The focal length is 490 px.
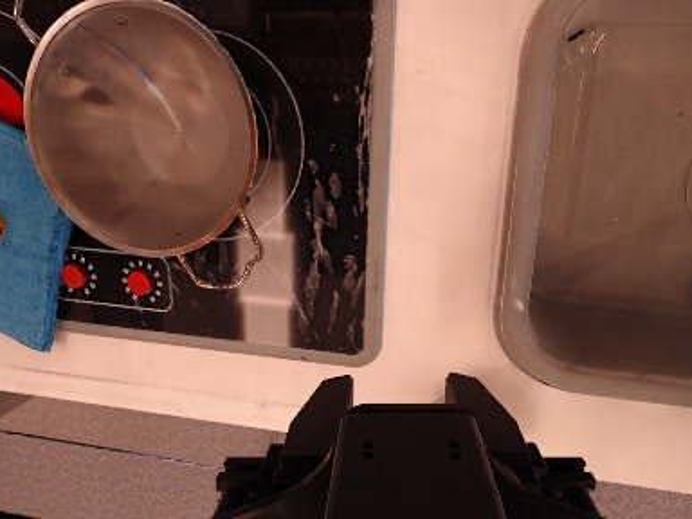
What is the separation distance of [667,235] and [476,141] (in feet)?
0.423

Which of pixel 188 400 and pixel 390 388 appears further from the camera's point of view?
pixel 188 400

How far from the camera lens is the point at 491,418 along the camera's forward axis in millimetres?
137

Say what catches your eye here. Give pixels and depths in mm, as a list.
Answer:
- silver metal pan [161, 103]: 224 mm

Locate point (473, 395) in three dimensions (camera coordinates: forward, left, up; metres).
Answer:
(0.152, -0.040, -0.043)

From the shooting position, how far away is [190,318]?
252mm

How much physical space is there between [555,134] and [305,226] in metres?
0.139

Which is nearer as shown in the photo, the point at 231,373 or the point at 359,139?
the point at 359,139

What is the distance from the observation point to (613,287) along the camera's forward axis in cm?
25.8

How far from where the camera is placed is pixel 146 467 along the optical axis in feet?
3.815

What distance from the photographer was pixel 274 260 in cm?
23.2

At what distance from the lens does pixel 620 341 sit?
227 millimetres

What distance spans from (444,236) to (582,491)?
117mm

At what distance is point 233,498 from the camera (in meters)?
0.126

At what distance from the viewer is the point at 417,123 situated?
0.204m

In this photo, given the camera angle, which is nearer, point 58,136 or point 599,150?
point 58,136

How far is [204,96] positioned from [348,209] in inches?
3.13

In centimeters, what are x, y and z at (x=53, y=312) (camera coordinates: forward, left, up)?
(26.7, 15.0, -2.7)
